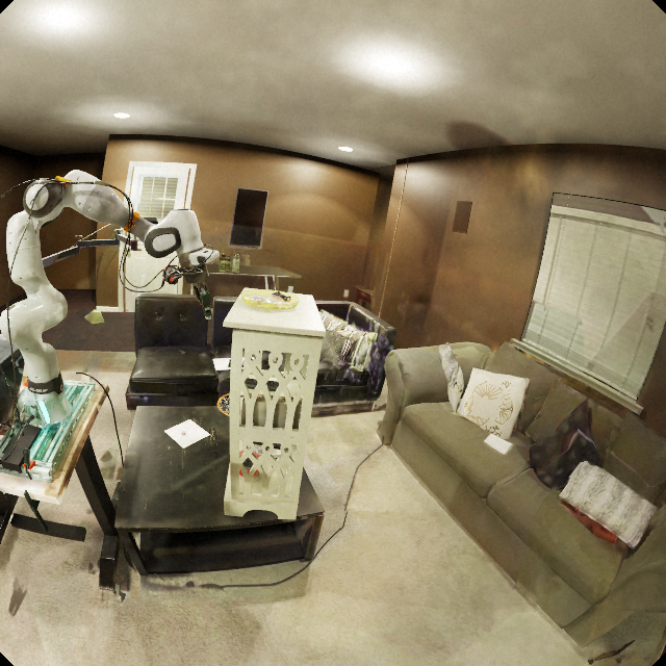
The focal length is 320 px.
Prompt: Which is nearer in depth, the white paper napkin at (189, 436) or the white shelf stand at (298, 338)? Answer in a sentence.
Response: In this photo, of the white paper napkin at (189, 436) and the white shelf stand at (298, 338), the one closer to the camera is the white shelf stand.

Prompt: Which is nearer in depth, pixel (419, 358) or the yellow plate at (278, 305)? Answer in a sentence.
Response: In this photo, of pixel (419, 358) and the yellow plate at (278, 305), the one closer to the camera is the yellow plate at (278, 305).

Prompt: Which is nearer in depth, pixel (178, 384) or pixel (285, 533)? Answer in a sentence.
Response: In this photo, of pixel (178, 384) and pixel (285, 533), the one closer to the camera is pixel (285, 533).

Prompt: Which is nearer in depth, pixel (120, 612) or pixel (388, 374)? Answer in a sentence.
Response: In this photo, of pixel (120, 612) and pixel (388, 374), the one closer to the camera is pixel (120, 612).

